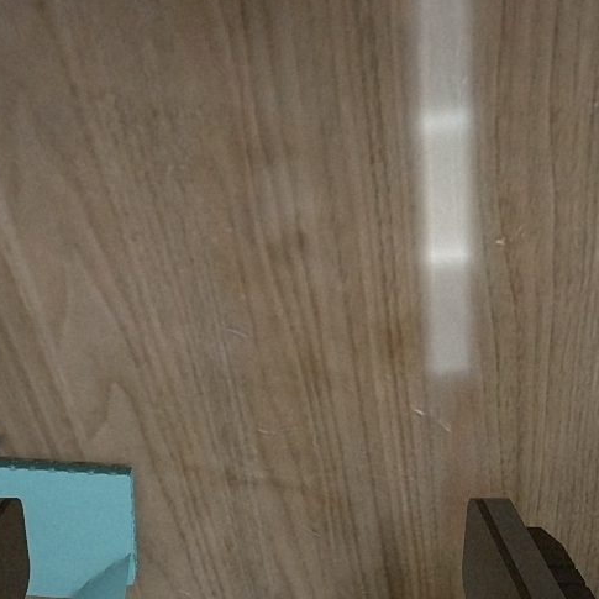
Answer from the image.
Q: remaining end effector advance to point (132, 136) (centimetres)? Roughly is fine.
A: Around 15 centimetres forward.
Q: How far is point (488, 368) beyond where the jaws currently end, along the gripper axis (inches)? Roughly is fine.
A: I'd say 7 inches.
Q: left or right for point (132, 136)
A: Should be left.
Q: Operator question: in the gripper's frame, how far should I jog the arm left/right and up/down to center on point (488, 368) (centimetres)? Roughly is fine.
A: The gripper should go 10 centimetres to the right and 4 centimetres down.
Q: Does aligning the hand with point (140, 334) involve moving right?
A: no
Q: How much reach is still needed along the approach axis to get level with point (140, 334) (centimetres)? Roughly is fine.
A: 17 centimetres in the pointing direction.
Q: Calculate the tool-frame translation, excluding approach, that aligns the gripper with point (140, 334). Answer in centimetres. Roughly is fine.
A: In the tool frame, pointing the fingers straight at point (140, 334) calls for a shift of 6 centimetres to the left and 2 centimetres down.
